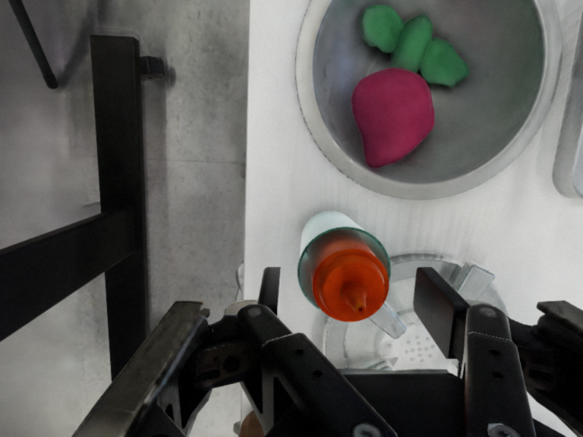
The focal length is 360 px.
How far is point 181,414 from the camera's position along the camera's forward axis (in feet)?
0.341

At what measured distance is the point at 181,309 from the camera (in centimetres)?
10.9

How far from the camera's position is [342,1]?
0.231 m

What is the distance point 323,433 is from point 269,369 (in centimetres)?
2.6

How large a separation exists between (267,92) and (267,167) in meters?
0.047

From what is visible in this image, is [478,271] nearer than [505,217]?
Yes

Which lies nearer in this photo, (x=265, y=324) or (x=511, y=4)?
(x=265, y=324)

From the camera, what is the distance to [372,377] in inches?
3.62

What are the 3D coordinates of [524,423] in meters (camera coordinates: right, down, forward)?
(0.045, 0.040, 0.069)

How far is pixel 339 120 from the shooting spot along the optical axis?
0.268 meters

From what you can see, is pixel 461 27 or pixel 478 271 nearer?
pixel 478 271

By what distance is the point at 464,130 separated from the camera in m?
0.268

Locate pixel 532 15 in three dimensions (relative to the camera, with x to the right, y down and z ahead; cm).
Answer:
(14.8, -12.5, 22.0)

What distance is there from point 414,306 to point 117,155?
1.852 feet

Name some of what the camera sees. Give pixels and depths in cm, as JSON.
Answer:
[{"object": "magenta toy", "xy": [386, 112], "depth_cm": 23.7}, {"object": "orange bottle", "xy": [341, 293], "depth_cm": 15.2}]

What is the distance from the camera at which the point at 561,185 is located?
233mm

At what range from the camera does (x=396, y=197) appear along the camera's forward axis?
0.238 metres
